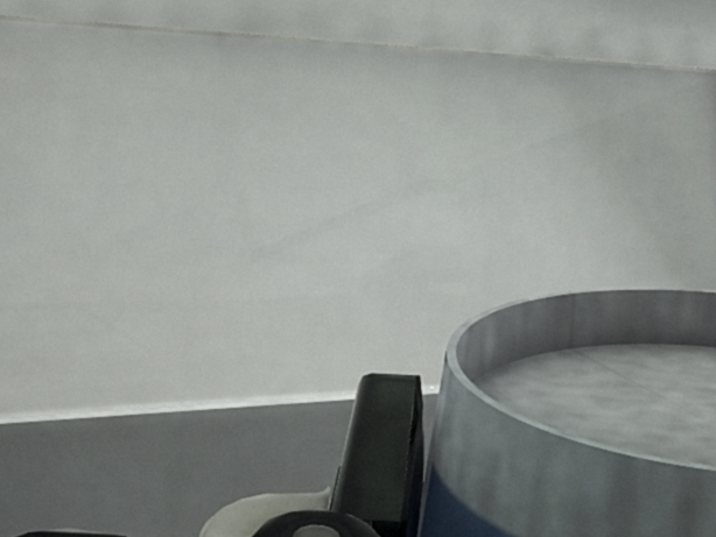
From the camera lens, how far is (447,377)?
0.139 m

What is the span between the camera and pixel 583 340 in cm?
16.8

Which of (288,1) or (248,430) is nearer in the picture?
(288,1)

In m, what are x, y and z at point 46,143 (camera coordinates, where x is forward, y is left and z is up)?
(0.360, 0.080, 0.032)

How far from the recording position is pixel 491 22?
390mm

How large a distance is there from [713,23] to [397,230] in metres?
0.114

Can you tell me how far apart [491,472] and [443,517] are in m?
0.011

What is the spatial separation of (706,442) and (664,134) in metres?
0.325

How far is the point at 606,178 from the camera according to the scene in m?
0.437

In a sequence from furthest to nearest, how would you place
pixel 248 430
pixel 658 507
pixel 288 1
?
pixel 248 430 → pixel 288 1 → pixel 658 507

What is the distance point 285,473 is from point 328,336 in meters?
0.042

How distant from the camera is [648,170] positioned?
1.462ft

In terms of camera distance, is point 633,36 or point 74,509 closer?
point 74,509

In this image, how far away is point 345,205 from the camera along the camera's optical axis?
1.296 ft

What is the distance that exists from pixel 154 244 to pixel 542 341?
0.717ft

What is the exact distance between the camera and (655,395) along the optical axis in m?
0.152

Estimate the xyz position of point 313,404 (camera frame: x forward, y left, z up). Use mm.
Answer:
(402, 13, -39)

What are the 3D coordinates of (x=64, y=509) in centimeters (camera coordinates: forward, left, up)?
(36.8, 7.6, -6.3)

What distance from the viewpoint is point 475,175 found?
1.364 ft

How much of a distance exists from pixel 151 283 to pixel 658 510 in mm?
264

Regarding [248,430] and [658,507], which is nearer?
[658,507]

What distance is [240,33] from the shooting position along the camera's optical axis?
15.23 inches

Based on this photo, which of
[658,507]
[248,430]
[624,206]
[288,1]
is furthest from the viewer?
[624,206]
